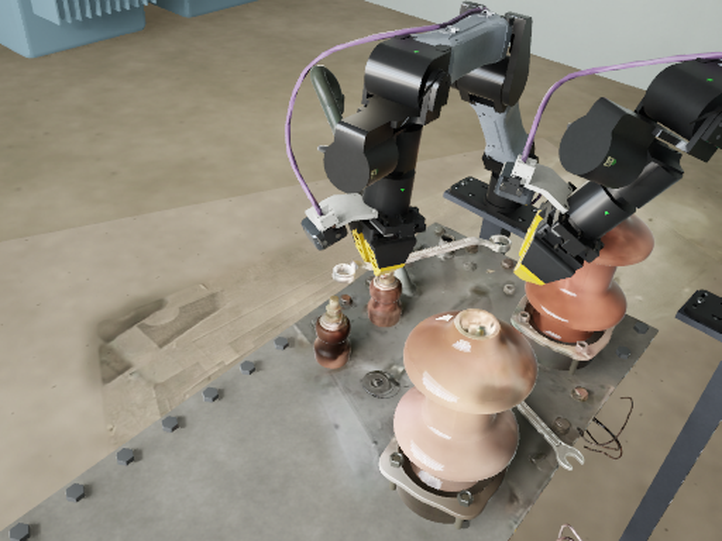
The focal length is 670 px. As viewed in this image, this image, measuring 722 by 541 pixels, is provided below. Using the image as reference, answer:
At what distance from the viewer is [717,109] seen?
606 mm

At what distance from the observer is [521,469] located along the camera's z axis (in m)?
0.794

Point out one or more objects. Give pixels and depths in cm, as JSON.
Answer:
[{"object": "silver ring spanner", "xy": [439, 250], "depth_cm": 88.0}, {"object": "long grey pipe", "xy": [319, 72], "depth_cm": 96.3}, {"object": "silver open end wrench", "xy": [523, 409], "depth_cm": 86.1}, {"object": "large tan ceramic bushing", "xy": [474, 398], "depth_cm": 60.4}, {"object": "dark washer", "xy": [367, 379], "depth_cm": 88.3}, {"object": "small brown bushing", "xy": [332, 340], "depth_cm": 86.9}]

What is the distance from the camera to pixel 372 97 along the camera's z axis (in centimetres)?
73.7

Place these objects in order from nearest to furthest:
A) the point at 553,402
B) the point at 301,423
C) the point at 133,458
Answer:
the point at 133,458, the point at 301,423, the point at 553,402

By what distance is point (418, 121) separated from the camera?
0.706m

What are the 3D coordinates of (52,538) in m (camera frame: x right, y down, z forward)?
(-0.317, 0.276, 0.688)

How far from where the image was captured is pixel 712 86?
609 mm

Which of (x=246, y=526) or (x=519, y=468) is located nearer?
(x=246, y=526)

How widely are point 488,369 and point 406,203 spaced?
0.245 m

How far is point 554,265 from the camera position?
0.719 meters

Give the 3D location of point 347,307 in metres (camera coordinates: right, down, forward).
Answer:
(-0.020, 0.056, 0.995)

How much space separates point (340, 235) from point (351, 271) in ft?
0.282

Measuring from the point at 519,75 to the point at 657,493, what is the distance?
0.834 m

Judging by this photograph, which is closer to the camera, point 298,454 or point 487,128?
point 298,454

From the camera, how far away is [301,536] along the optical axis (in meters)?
0.709

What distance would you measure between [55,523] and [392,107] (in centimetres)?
56.5

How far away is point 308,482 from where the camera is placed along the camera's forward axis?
2.495 ft
